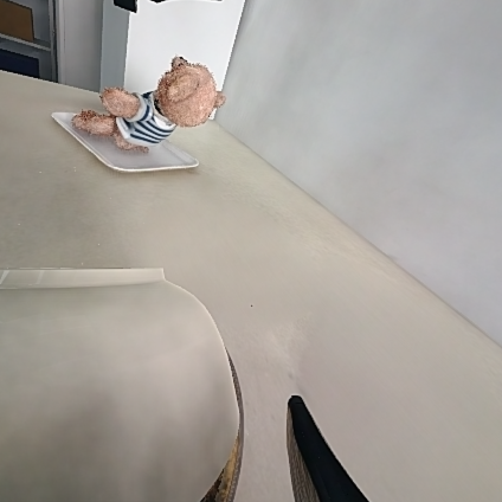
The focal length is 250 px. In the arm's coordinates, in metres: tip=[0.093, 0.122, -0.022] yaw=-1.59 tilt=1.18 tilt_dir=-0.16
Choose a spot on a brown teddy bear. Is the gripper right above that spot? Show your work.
Brown teddy bear: at (190, 100)
Where the gripper would land: (221, 453)
Offset right in the image ≈ -0.114 m
Offset up in the image ≈ 0.413 m
Image right, in the arm's axes = (cos(yaw), sin(yaw)) = (cos(-1.59), sin(-1.59)) = (-0.019, -1.000)
Image up, in the arm's axes = (-sin(yaw), cos(yaw)) = (1.000, -0.019)
Move = offset right × image right + offset up × image up = -0.114 × (-0.019, -1.000) + 0.413 × (1.000, -0.019) = (0.415, 0.106) m
New position = tip + move = (0.093, 0.122) + (0.415, 0.106) = (0.508, 0.228) m
Length of the move = √(0.415² + 0.106²) = 0.428 m
Lined up (within 0.02 m)? 0.428 ≥ 0.02, so no
